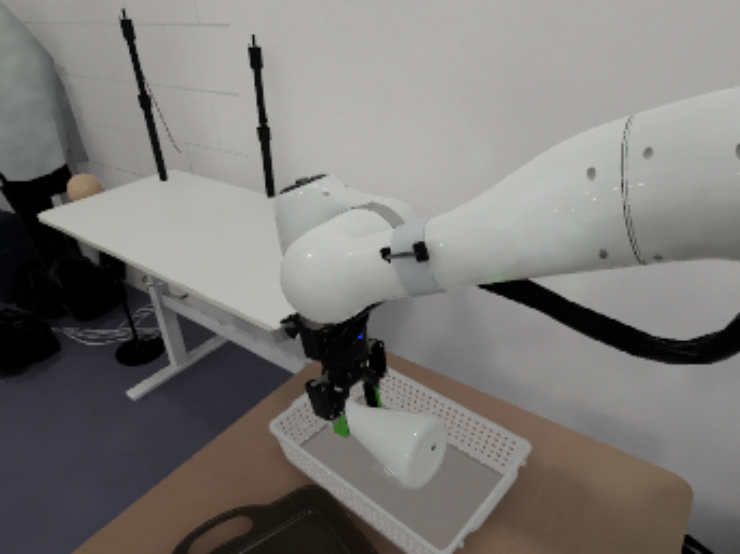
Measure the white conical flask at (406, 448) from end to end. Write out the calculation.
Physical size: about 12.0 cm
Endpoints: (358, 440), (444, 455)
Size in pixels = sqrt((444 - 358)^2 + (455 - 440)^2) = 87 px
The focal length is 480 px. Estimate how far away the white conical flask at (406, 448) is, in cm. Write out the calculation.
Depth = focal length * physical size / size in pixels = 480 * 12.0 / 87 = 66.2 cm
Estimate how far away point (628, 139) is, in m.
0.33
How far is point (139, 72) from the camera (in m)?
1.70
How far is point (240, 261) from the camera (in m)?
1.34
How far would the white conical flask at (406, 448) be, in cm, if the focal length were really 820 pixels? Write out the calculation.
Depth = focal length * physical size / size in pixels = 820 * 12.0 / 87 = 113.1 cm
